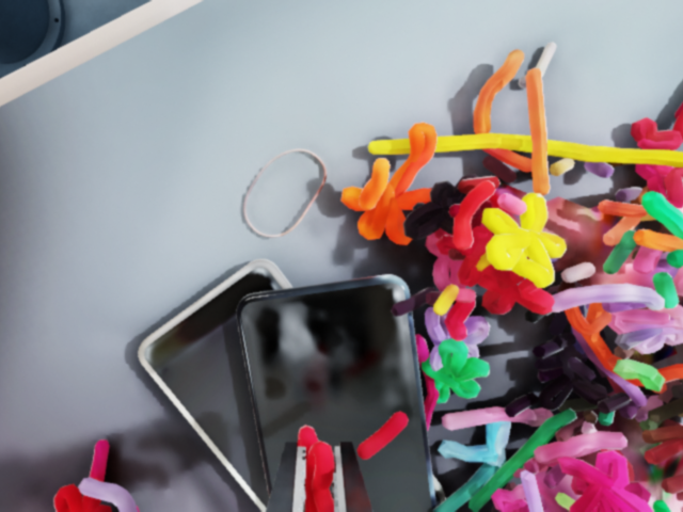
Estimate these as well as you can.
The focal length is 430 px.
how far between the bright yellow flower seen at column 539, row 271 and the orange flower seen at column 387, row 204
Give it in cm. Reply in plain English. The straight-line distance between the bright yellow flower seen at column 539, row 271 and the orange flower seen at column 387, row 204 is 6.9 cm.
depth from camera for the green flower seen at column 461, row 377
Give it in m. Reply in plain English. The distance between the lens and the green flower seen at column 461, row 377 is 0.210 m.
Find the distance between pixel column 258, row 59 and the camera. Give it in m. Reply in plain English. In this image, the depth of pixel column 258, row 59 is roughly 0.200 m.
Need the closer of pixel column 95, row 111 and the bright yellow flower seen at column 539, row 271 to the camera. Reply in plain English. Out of pixel column 95, row 111 and the bright yellow flower seen at column 539, row 271, closest to the camera is the bright yellow flower seen at column 539, row 271.
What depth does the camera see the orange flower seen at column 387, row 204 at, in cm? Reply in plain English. In camera coordinates, the orange flower seen at column 387, row 204 has a depth of 19.9 cm.
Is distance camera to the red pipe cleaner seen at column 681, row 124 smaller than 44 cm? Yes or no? yes
